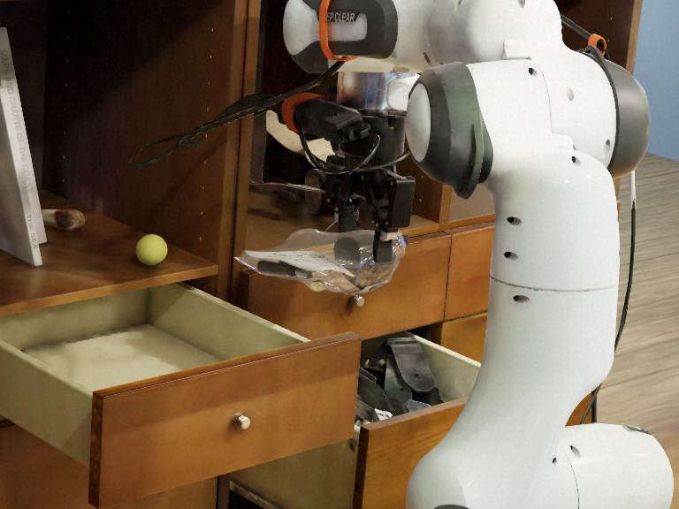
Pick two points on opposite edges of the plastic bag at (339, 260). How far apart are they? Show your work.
Real span ≈ 18.9 cm
Edge pixels: (236, 259), (399, 262)
Apparent span = √((399 - 236)² + (262 - 259)²) = 163 px
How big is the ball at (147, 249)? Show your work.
Real span ≈ 3.6 cm
Edge pixels: (136, 249), (167, 249)
Apparent span = 167 - 136 = 31 px
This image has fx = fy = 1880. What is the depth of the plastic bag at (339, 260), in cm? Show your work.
Depth = focal length × real span / apparent span = 1880 × 18.9 / 163 = 218.0 cm
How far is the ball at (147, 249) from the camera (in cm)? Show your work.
Depth = focal length × real span / apparent span = 1880 × 3.6 / 31 = 218.3 cm
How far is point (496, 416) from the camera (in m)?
1.580
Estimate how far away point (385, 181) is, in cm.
210.2
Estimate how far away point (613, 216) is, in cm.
157.4
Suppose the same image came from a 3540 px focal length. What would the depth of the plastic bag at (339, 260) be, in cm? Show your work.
Depth = focal length × real span / apparent span = 3540 × 18.9 / 163 = 410.5 cm
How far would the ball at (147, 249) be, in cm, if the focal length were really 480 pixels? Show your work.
Depth = focal length × real span / apparent span = 480 × 3.6 / 31 = 55.7 cm
